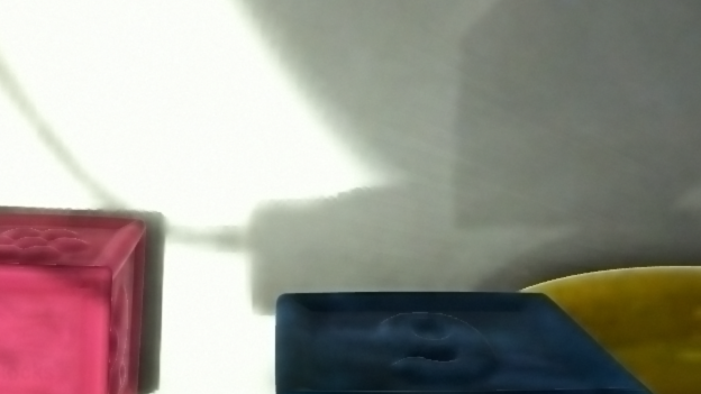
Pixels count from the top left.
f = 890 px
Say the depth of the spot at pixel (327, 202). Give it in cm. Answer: It's about 26.7 cm away.
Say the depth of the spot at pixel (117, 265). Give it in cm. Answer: It's about 21.6 cm away.
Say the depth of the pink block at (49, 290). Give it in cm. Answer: It's about 20.8 cm away.
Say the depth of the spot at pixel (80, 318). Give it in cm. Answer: It's about 21.0 cm away.
